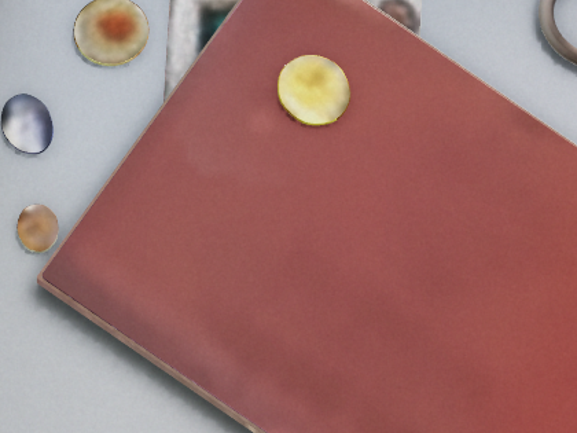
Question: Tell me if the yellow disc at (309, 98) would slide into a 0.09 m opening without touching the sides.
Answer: Yes.

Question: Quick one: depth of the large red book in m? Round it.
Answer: Roughly 1.3 m.

